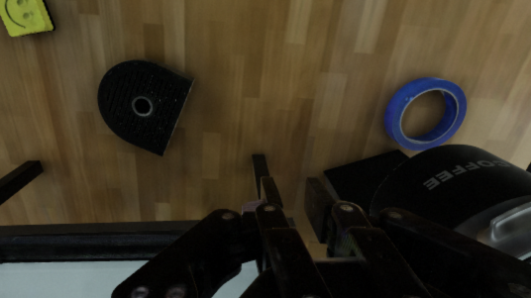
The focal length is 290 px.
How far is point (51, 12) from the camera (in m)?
0.365
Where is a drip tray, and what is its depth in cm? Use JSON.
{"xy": [106, 88], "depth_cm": 37.7}
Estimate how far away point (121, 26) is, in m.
0.373
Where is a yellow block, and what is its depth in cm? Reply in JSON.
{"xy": [17, 13], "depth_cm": 34.7}
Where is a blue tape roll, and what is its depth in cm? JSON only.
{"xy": [409, 89], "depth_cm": 39.5}
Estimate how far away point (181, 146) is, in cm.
44.8
